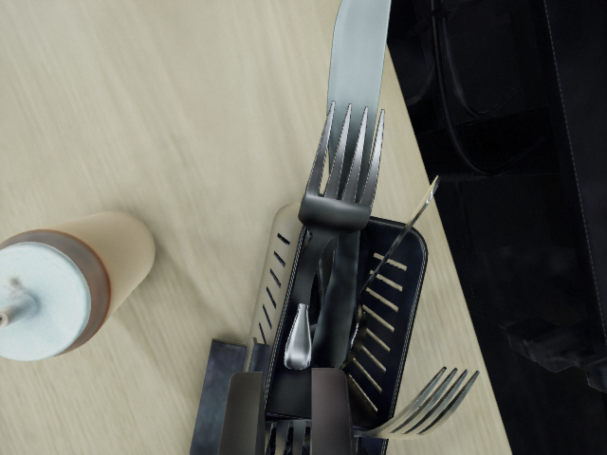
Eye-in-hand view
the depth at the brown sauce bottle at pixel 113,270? 0.222 m
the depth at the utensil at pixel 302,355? 0.310 m
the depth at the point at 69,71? 0.331 m
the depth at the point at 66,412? 0.346 m
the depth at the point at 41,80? 0.329 m
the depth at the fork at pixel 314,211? 0.218 m
